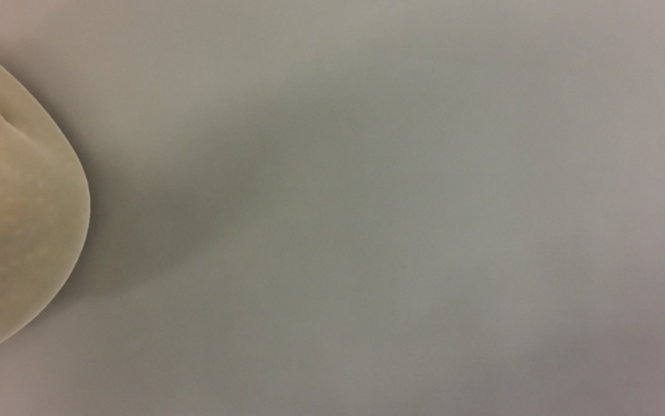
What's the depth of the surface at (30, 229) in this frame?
Roughly 15.1 cm.

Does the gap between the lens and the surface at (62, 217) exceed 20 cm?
No.

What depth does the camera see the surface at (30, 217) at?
Roughly 15.0 cm.

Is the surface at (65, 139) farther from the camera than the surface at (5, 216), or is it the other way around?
The surface at (65, 139).

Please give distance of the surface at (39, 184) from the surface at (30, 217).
Roughly 0.7 cm.

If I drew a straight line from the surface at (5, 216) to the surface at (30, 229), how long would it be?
Roughly 0.6 cm.

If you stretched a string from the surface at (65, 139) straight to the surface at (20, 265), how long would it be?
Roughly 4.2 cm.

